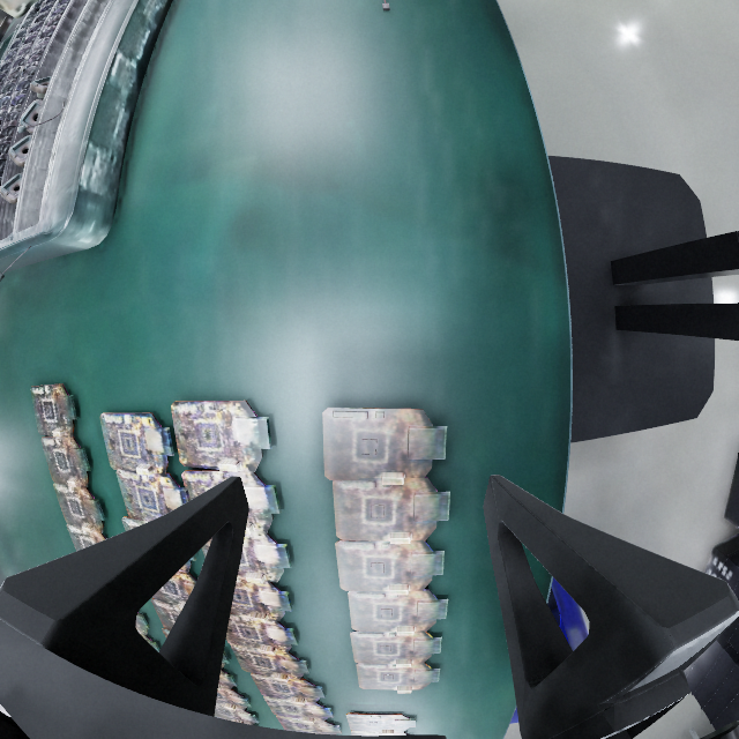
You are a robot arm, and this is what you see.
[request] How far would I have to move to get from the circuit board located at x=348, y=440 to pixel x=525, y=340 in a straight line, in millimeters?
[reply] Approximately 103 millimeters
[request] How far from pixel x=679, y=492 is pixel x=454, y=729, in millimeters?
[reply] Approximately 1239 millimeters
[request] How long would a straight line from pixel x=246, y=79 to pixel x=128, y=66 be, in millimeters?
[reply] Approximately 95 millimeters
[request] Which is closer: pixel x=679, y=492, the circuit board located at x=348, y=440?
[reply] The circuit board located at x=348, y=440
[request] Where along the depth axis is pixel x=92, y=141, counting from the camera, in millimeters?
[reply] Approximately 141 millimeters
